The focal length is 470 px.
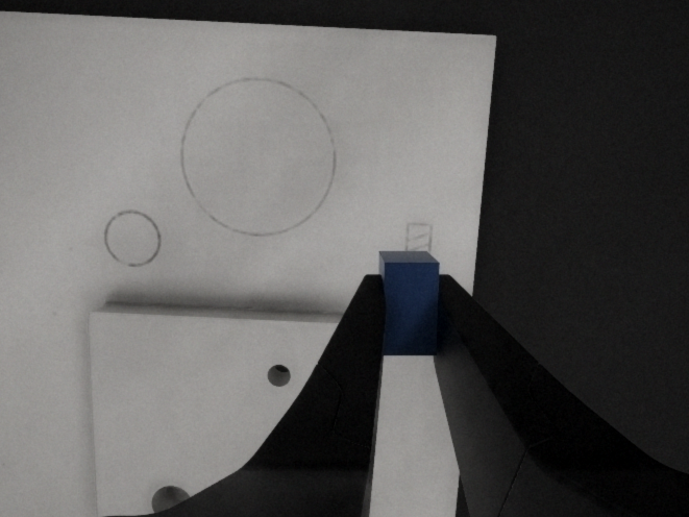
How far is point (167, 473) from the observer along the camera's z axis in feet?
0.632

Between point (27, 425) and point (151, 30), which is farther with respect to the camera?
point (27, 425)

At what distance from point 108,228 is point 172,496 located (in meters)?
0.122

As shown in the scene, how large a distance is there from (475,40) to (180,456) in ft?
0.663

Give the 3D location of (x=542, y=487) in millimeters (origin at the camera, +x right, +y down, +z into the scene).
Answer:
(26, 30, 60)

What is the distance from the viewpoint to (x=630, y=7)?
0.180 meters

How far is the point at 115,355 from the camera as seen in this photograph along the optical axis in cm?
18.5

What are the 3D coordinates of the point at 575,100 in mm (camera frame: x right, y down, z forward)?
(93, -63, 186)

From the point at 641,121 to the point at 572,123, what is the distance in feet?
0.091

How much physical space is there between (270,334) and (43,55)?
13.8 cm

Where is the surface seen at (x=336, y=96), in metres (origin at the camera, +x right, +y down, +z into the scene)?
(-0.003, -0.063, 0.181)

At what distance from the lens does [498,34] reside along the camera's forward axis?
182 millimetres

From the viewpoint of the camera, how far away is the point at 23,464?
0.208m

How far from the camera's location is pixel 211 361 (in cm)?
18.4

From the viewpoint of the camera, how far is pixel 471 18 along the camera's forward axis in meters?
0.181

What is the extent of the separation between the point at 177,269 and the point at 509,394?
0.505 feet

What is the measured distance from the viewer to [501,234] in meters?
0.195

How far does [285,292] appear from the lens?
194mm

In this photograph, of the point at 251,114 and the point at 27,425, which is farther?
the point at 27,425

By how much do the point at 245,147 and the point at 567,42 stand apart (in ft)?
0.437
